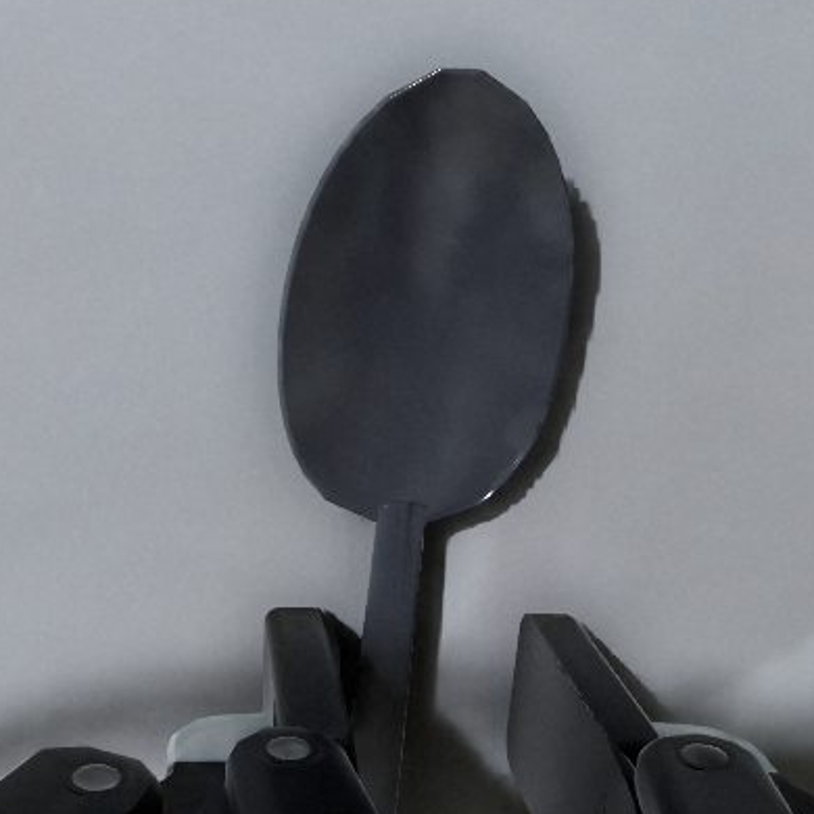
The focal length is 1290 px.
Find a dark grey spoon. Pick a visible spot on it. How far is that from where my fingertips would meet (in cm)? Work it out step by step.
Where the fingertips would meet: at (419, 674), depth ≈ 17.0 cm
Dark grey spoon: at (472, 176), depth ≈ 14.1 cm
Forward = object depth - fingertip depth = 14.1 - 17.0 = -2.9 cm
Right of the fingertips ≈ 0.1 cm
Down from the fingertips ≈ -5.7 cm
Straight-line distance = √(forward² + right² + down²) = √((-2.9)² + 0.1² + (-5.7)²) = 6.4 cm
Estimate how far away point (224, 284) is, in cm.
15.3
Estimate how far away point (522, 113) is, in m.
0.133
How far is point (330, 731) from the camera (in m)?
0.133
